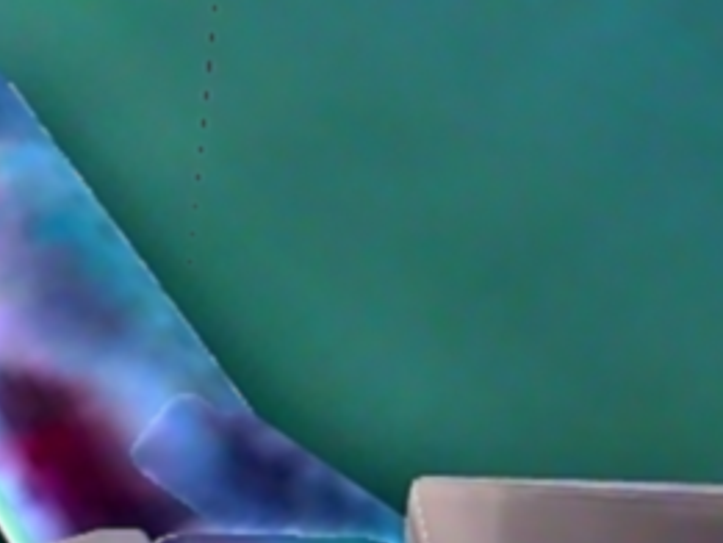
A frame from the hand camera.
The distance from the camera to pixel (253, 491) is 8.2 cm.
Comparing how far pixel (128, 65) and pixel (148, 464) are from the camera, the nearer is pixel (148, 464).
The distance between the camera and pixel (59, 502) comes out to 7.9 cm.
Along the camera's viewing axis, pixel (328, 223) is 10.6 cm out.
A straight line from pixel (253, 491) to pixel (148, 464) would be 0.6 cm long.
The estimated depth of pixel (234, 331) from the camera is 10.1 cm.
In camera coordinates, pixel (270, 214) has a depth of 10.6 cm.
